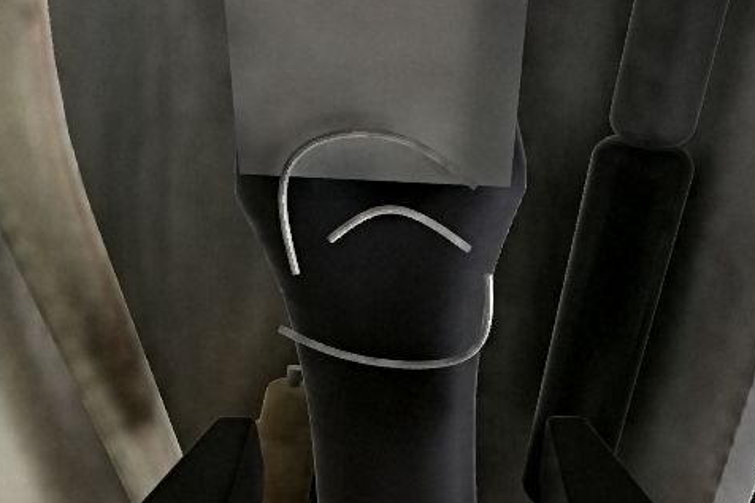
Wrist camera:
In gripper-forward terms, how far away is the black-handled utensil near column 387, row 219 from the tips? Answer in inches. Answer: 0.4 in.
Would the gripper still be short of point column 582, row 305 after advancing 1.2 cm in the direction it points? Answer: Yes.
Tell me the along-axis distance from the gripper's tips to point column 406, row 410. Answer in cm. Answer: 0.6 cm.
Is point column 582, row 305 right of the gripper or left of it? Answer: Right.
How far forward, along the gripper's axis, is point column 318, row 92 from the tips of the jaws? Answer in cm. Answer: 0.7 cm.
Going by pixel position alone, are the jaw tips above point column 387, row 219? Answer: No.
